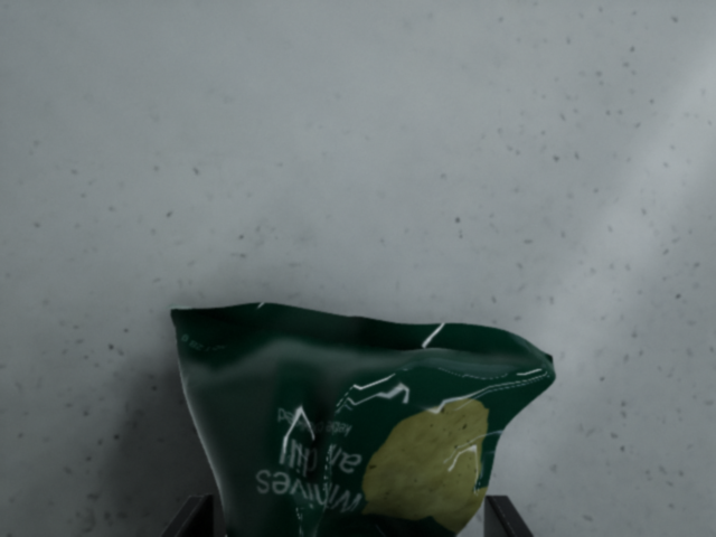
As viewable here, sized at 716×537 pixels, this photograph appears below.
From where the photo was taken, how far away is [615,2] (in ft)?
0.78

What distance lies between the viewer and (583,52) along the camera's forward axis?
23.5 centimetres

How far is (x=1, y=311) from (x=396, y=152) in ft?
0.58

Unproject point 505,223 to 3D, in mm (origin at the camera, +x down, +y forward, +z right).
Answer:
(-19, 221, 62)

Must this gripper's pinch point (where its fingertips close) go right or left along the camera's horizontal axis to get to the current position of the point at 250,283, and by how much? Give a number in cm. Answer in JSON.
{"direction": "left", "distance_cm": 4.2}

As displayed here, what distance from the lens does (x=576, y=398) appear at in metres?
0.21

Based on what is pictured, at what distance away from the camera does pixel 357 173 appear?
0.22 meters

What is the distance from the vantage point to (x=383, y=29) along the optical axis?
0.24m

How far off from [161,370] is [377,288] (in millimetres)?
93

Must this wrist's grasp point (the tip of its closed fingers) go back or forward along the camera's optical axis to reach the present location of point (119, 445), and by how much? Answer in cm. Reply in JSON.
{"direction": "forward", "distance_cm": 2.7}

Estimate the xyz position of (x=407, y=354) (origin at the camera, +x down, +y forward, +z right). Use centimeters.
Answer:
(2.4, 14.9, 1.4)

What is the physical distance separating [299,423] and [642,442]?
0.15 m

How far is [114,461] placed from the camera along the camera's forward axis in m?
0.20

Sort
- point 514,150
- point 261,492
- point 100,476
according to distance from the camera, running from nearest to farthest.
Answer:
point 261,492 → point 100,476 → point 514,150

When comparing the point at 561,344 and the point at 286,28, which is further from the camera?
the point at 286,28

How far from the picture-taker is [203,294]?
0.21m

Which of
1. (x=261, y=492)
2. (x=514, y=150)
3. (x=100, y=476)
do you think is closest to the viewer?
(x=261, y=492)

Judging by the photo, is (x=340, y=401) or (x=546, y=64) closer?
(x=340, y=401)

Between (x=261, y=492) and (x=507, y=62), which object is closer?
(x=261, y=492)

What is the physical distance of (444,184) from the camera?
22.4cm

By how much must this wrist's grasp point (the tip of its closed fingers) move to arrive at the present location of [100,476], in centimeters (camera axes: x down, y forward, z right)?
(0.0, 2.5, -9.8)

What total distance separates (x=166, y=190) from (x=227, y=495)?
13.7 cm

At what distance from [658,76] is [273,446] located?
0.23 meters

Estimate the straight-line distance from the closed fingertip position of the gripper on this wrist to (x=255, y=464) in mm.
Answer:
62

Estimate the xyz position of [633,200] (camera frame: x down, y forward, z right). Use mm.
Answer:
(-29, 223, 118)

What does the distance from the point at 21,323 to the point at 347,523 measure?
155mm

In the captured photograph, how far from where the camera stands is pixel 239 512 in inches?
5.01
